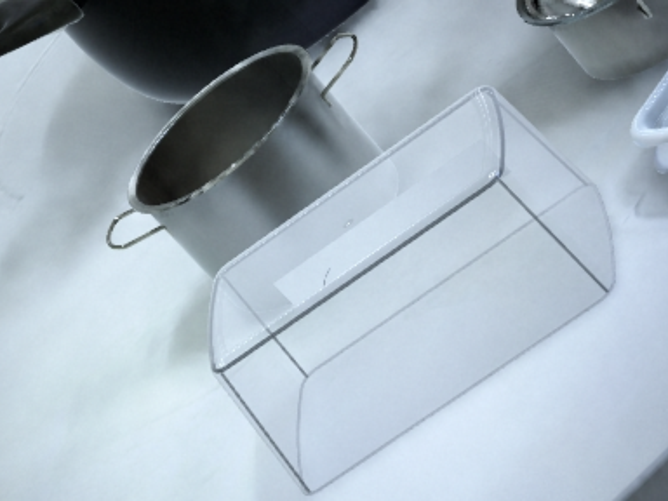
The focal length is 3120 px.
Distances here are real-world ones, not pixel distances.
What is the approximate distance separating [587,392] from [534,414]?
23 millimetres

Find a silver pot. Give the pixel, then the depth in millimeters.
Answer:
(232, 171), 1248 millimeters

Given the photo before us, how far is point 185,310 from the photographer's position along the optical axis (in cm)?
135.5

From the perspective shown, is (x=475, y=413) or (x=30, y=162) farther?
(x=30, y=162)

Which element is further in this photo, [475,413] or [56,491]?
[56,491]

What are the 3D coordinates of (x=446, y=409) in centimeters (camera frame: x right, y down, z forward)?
(4.1, 5.8, 113.0)

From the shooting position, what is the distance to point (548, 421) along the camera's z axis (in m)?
1.074

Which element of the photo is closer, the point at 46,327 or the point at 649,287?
the point at 649,287

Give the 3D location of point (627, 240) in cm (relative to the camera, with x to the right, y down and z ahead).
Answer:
(10.6, -0.3, 113.3)

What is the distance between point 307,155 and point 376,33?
19.4 cm

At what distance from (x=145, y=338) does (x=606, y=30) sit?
0.267 m

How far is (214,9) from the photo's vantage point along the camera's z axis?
146.2 cm

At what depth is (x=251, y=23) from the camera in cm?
146.5

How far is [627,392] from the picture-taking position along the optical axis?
1054 mm

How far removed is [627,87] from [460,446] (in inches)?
7.66

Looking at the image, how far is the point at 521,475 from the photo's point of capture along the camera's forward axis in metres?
1.060

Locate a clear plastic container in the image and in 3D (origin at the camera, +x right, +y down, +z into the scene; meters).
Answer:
(460, 218), at (0.044, -0.011, 1.101)

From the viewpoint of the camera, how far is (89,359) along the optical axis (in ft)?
4.548

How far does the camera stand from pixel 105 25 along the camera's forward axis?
4.903ft
